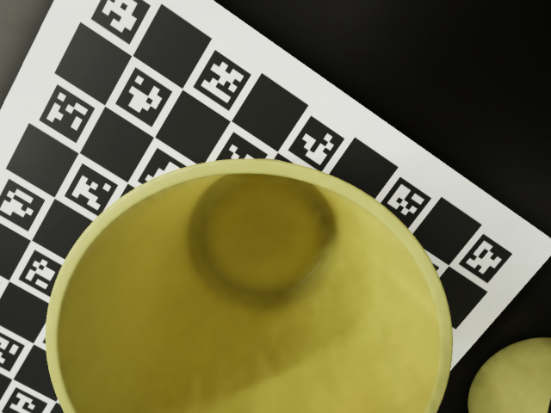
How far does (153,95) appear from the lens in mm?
145

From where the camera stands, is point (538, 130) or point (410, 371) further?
point (538, 130)

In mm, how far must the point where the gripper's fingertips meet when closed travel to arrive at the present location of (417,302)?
35

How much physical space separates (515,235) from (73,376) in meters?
0.153

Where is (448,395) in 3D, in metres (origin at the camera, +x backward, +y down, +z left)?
(-0.182, 0.083, -0.076)

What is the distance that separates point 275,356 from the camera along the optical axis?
13.1 centimetres

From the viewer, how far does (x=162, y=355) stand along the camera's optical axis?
11.3 cm

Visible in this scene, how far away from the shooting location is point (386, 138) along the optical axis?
14.8 cm

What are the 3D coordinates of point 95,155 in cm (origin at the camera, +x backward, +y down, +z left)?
(-15.0, -1.9, 6.5)

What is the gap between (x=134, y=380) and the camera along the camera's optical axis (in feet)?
0.330

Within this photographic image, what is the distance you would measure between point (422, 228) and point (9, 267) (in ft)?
0.524

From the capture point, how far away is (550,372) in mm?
149

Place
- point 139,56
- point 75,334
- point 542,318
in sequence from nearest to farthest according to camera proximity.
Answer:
point 75,334
point 139,56
point 542,318

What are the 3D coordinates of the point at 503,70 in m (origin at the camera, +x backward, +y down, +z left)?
(-0.149, -0.049, -0.082)

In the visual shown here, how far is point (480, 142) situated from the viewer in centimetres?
15.5

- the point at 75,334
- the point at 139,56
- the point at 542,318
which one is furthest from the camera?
the point at 542,318

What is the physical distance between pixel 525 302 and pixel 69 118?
0.192m

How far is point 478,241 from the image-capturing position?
0.157m

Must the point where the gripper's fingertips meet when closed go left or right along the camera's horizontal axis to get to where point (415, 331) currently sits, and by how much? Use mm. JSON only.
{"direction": "right", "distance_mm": 32}

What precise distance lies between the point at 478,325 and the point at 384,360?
8.6 cm

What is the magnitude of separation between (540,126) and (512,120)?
1.1cm

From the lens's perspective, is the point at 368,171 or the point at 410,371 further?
the point at 368,171

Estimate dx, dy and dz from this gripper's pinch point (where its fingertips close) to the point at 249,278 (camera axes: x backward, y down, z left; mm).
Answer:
(-82, -6, 9)

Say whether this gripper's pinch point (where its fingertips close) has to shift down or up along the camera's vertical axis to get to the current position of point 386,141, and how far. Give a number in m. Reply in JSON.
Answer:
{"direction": "up", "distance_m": 0.057}

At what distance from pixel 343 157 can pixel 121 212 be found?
95 mm

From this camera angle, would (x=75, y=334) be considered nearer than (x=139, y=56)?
Yes

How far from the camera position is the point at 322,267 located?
155mm
